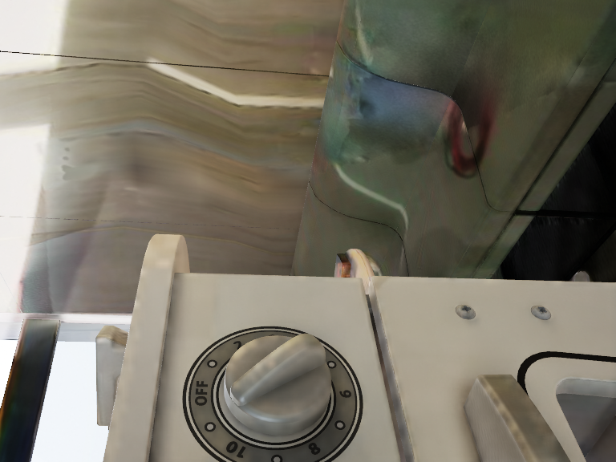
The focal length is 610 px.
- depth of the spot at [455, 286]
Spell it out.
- ten inches
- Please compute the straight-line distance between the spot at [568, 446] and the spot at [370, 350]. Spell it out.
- three inches
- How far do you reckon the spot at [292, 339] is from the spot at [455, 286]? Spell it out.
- three inches
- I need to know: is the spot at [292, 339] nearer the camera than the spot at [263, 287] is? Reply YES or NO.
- YES
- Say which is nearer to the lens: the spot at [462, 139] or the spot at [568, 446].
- the spot at [568, 446]
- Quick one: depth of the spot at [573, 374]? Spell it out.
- nine inches
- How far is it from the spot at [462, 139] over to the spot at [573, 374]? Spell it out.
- seventy-two inches
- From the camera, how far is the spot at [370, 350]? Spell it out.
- nine inches
